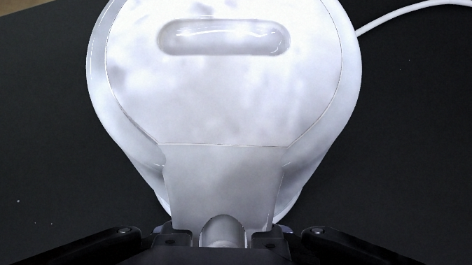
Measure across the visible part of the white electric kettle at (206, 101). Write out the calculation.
Actual size ≈ 11.6 cm
Opposite edges: (128, 157), (342, 6)
Apparent size = √((342 - 128)² + (157 - 6)²) = 262 px
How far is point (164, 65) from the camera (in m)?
0.151
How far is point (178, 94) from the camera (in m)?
0.147
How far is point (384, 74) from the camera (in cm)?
35.7
